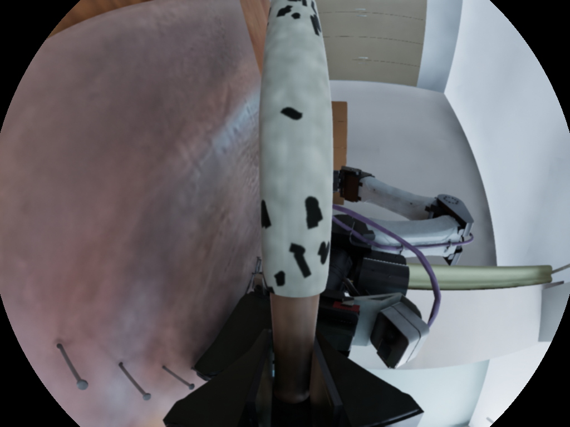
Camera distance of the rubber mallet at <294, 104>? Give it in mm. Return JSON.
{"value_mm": 64}
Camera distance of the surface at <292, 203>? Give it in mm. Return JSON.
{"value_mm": 67}
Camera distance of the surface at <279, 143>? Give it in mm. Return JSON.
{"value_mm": 66}
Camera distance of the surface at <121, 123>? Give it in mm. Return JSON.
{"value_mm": 63}
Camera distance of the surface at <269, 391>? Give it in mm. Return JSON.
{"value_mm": 72}
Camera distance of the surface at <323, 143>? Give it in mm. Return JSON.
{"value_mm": 67}
